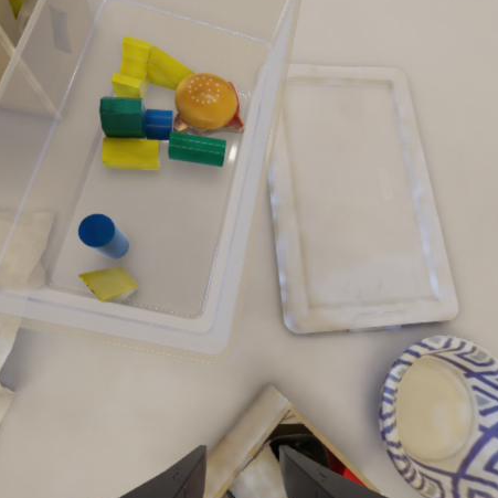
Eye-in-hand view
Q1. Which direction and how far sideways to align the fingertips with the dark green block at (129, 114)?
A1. Roughly 10.7 cm left for the dark green block at (129, 114).

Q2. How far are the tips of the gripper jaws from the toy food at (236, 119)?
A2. I'd put it at 31.5 cm.

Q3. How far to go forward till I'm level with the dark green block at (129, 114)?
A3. Approximately 12.0 cm.

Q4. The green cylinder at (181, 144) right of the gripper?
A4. No.

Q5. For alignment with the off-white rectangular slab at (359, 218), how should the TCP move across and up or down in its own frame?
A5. In the end effector's frame, pointing the fingers straight at the off-white rectangular slab at (359, 218) calls for a shift of 14.8 cm right and 15.6 cm up.

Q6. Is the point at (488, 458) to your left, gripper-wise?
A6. No.

